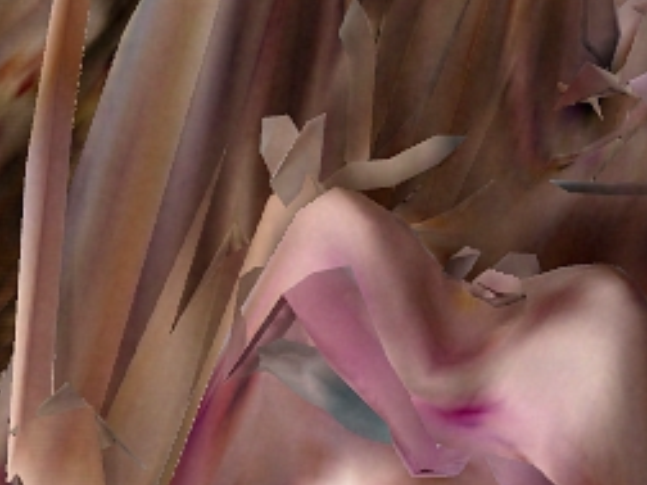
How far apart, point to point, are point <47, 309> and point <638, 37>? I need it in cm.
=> ~7.6 cm
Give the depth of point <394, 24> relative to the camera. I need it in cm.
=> ~40.9 cm
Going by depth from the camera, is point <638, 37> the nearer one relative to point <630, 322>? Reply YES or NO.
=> NO
